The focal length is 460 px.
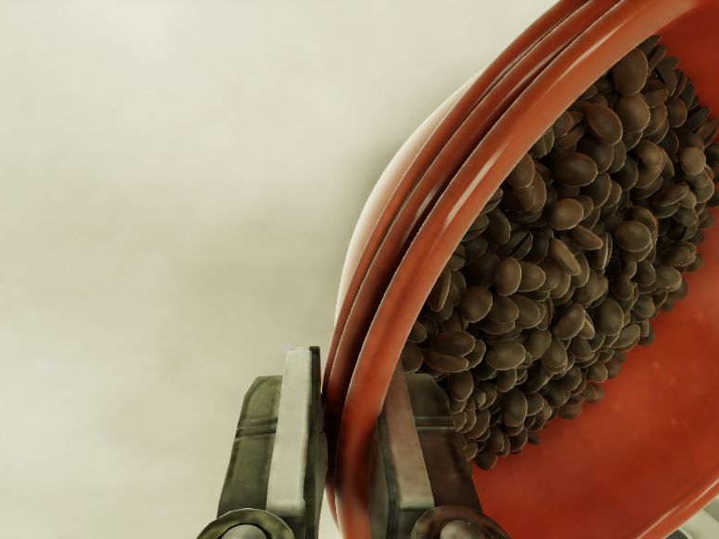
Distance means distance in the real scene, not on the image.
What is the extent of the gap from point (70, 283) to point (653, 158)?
0.155 meters

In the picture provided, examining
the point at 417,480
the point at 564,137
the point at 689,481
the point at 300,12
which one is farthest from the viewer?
the point at 689,481

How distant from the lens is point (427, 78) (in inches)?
5.91

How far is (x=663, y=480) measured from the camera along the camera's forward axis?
0.519ft

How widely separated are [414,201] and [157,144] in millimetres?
88

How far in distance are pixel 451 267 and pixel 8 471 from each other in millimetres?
152

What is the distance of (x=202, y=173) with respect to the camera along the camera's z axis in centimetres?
13.1

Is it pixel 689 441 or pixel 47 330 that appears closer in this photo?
pixel 47 330

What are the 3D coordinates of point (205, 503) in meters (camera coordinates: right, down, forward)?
(-0.062, 0.094, 0.181)

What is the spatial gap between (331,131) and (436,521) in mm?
115

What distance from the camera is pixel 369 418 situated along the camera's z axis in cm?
7.0

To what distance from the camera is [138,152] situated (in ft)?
0.397

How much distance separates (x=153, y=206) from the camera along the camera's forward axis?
0.420 ft

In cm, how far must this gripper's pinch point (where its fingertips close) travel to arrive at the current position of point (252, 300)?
6.7

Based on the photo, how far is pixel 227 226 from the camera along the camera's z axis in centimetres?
14.0

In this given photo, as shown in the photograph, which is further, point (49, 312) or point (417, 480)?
point (49, 312)

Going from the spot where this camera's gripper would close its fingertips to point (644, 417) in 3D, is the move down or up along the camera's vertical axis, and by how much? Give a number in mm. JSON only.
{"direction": "down", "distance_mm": 28}

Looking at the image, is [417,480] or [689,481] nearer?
[417,480]

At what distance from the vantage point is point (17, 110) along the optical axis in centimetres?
10.6

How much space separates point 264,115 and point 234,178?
0.066 feet

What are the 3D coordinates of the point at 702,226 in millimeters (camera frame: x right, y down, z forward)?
(109, -14, 156)

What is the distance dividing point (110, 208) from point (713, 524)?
0.379 meters

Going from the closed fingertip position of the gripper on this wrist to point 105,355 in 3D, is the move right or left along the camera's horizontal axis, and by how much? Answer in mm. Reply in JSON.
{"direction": "left", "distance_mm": 75}

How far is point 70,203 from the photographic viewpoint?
0.389 ft

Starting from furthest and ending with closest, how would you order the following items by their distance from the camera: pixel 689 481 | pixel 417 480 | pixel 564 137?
pixel 689 481
pixel 564 137
pixel 417 480

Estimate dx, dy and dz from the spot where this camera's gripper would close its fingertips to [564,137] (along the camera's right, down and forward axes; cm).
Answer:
(4.8, -5.2, 0.6)

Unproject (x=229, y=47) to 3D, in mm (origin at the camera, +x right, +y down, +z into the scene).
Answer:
(-35, -59, 121)
